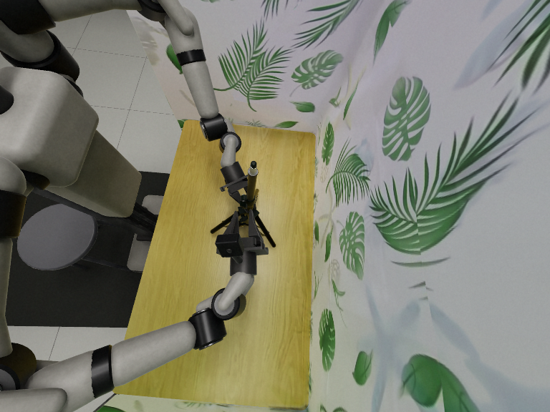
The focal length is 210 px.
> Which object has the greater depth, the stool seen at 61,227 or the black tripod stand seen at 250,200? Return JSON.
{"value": "stool"}
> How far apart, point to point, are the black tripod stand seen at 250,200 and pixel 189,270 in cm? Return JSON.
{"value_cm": 39.9}
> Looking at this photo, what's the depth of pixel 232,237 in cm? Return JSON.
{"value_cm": 37.4}
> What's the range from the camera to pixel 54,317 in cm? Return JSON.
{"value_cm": 127.5}
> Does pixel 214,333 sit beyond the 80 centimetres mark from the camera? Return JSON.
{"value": false}
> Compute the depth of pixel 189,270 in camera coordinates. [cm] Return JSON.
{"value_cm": 76.4}
